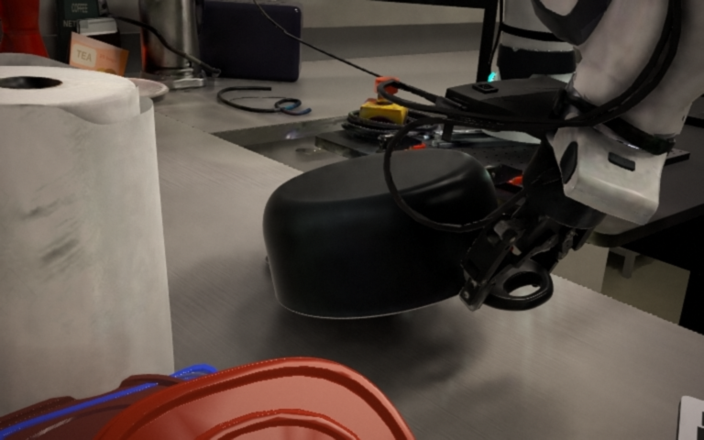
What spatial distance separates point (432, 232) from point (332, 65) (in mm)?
1752

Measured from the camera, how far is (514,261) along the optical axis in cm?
65.1

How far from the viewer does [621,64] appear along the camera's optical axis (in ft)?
1.770

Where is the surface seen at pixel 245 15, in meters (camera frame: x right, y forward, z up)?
(-0.270, 1.995, 0.517)

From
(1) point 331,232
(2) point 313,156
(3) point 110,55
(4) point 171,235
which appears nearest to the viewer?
(1) point 331,232

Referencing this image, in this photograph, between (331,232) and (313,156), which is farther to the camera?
(313,156)

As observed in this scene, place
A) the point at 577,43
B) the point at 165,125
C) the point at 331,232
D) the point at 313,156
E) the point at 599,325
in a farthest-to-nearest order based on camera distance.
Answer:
the point at 313,156 → the point at 165,125 → the point at 599,325 → the point at 331,232 → the point at 577,43

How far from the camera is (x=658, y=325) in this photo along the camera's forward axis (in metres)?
0.859

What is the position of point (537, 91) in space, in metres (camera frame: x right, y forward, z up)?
(0.153, 0.650, 0.106)

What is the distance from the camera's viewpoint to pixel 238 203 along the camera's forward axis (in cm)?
114.9

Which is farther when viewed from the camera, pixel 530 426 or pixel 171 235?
pixel 171 235

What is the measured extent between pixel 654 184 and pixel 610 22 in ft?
0.383

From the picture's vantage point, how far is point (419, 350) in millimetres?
773

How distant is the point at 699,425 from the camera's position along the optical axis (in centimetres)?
46.2

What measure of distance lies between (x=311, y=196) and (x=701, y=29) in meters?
0.373

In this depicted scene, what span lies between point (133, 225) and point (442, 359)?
1.190 feet

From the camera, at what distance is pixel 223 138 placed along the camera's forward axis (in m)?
1.547

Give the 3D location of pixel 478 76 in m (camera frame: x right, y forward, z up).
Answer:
(0.266, 1.666, 0.302)

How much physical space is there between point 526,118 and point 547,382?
28.5cm

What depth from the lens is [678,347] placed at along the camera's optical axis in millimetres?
814

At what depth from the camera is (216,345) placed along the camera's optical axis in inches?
29.82

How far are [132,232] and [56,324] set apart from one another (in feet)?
0.240

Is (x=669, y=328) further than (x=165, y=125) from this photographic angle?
No
